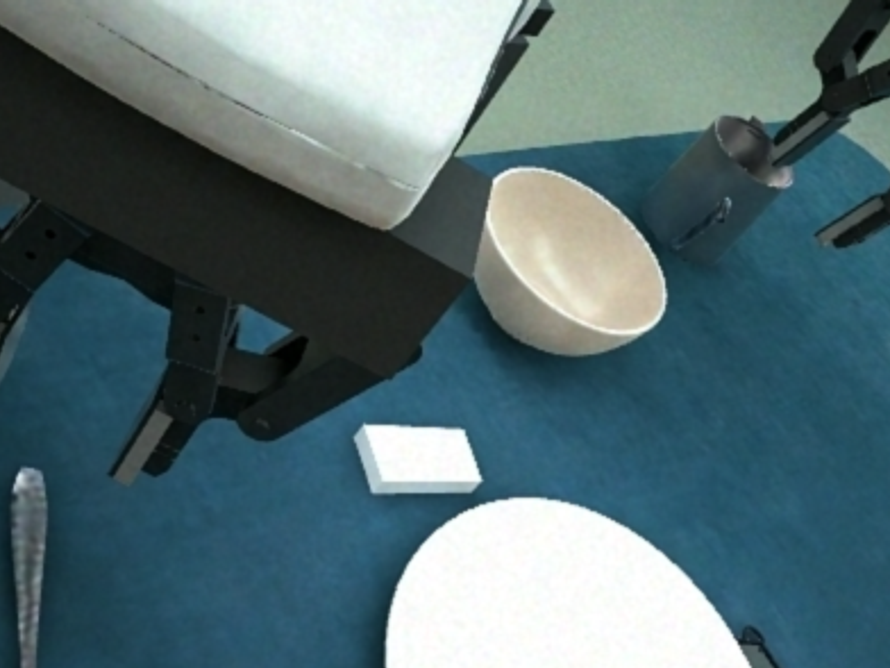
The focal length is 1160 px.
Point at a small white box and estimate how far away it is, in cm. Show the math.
Location: (418, 469)
Edges: (417, 427), (417, 493)
Span in pixels = 493 - 427 = 66 px
Real span: about 3.3 cm
Depth = focal length * real span / span in pixels = 1160 * 3.3 / 66 = 58.0 cm
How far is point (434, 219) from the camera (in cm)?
16.7
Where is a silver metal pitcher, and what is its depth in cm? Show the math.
Location: (714, 187)
Edges: (664, 247), (767, 136)
Span in pixels = sqrt((767 - 664)^2 + (247 - 136)^2) = 151 px
Real span: about 10.4 cm
Depth = focal length * real span / span in pixels = 1160 * 10.4 / 151 = 79.9 cm
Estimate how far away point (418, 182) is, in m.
0.144
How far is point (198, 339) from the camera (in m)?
0.267
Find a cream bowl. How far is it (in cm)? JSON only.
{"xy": [546, 266], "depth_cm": 69.4}
